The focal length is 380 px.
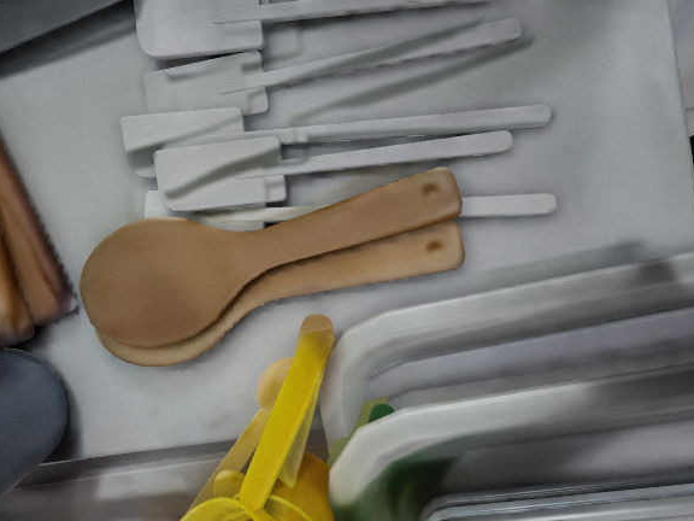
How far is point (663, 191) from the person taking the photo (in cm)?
20.9

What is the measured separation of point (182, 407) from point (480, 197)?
0.23 metres

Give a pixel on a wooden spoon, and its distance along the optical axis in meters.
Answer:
(157, 261), 0.230 meters

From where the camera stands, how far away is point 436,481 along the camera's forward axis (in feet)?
0.61

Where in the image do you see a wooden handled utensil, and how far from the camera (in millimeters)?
[12, 212], 247 millimeters

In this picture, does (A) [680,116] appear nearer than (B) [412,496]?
No

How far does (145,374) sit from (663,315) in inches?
12.18

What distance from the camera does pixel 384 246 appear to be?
0.730 feet

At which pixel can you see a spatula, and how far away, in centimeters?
(217, 186), 22.8 centimeters

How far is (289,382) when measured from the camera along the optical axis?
0.620 ft

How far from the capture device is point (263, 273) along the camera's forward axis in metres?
0.23

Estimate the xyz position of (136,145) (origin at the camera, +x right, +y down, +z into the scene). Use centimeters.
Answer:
(-12.9, -7.1, 23.8)

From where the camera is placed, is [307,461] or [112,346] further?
[112,346]

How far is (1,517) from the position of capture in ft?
0.88

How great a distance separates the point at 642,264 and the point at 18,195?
0.37 meters

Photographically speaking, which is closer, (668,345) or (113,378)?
(668,345)

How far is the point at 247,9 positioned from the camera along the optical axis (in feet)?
0.74

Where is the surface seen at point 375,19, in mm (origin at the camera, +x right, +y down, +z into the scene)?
(17, -143, 226)

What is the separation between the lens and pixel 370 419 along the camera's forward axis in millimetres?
188

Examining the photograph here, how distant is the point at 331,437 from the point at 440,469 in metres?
0.06

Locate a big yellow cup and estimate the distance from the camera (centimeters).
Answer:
(272, 437), 17.9 centimeters
